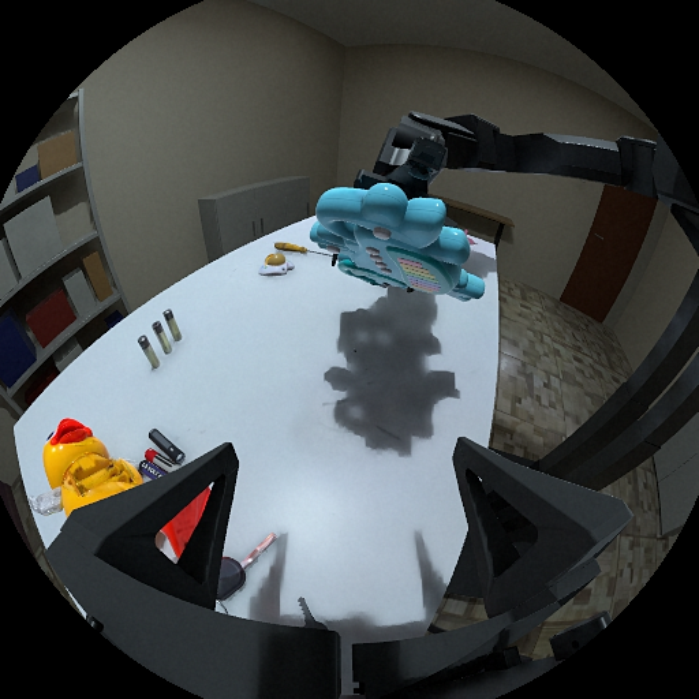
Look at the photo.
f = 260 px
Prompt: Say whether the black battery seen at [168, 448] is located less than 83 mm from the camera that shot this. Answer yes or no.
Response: no

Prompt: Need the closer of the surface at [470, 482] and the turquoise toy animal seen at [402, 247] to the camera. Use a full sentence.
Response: The nearer to the camera, of the surface at [470, 482] and the turquoise toy animal seen at [402, 247], is the surface at [470, 482].

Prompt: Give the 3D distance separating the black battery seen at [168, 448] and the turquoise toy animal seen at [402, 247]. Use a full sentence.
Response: From the black battery seen at [168, 448] to the turquoise toy animal seen at [402, 247] it is 264 mm.

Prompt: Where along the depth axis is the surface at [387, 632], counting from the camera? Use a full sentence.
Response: Measured from the camera, the surface at [387, 632] is 112 mm away.

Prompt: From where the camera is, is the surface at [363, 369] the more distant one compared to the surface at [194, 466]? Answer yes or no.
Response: yes

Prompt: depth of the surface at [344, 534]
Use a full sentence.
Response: The surface at [344, 534] sits 176 mm from the camera.

